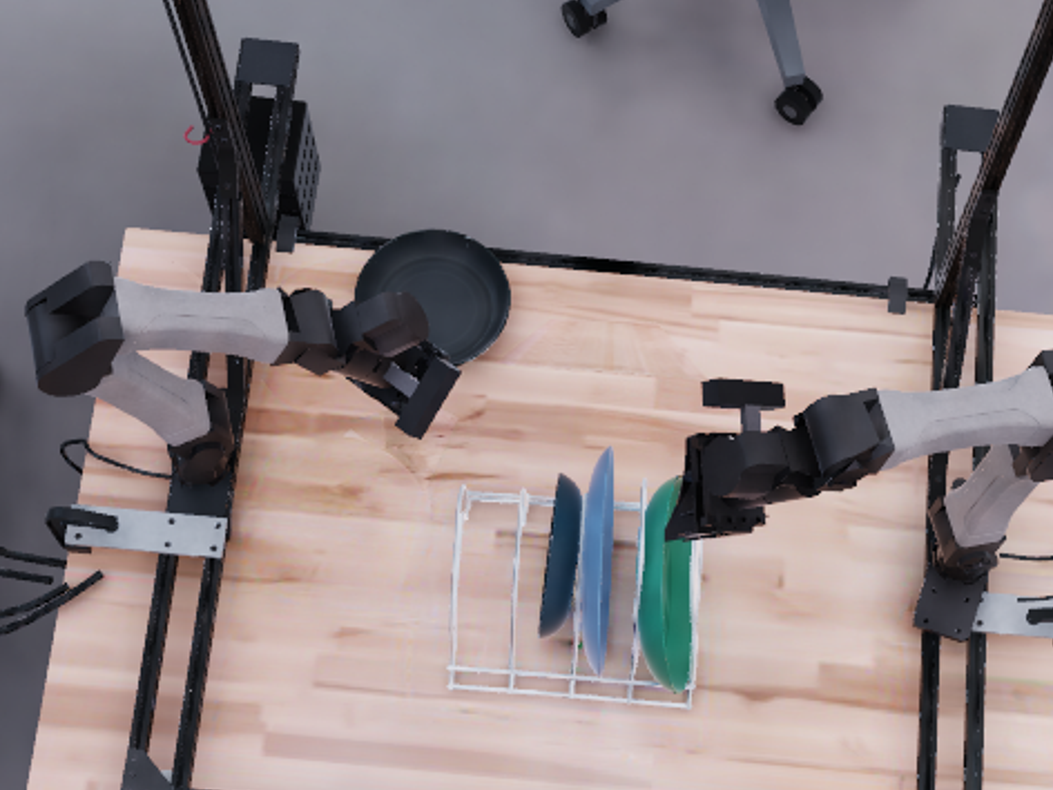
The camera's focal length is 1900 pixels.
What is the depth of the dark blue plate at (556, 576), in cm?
215.4
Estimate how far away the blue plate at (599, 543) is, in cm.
209.5
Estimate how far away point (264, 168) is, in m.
2.417
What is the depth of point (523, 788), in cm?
221.6
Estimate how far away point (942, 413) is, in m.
1.806
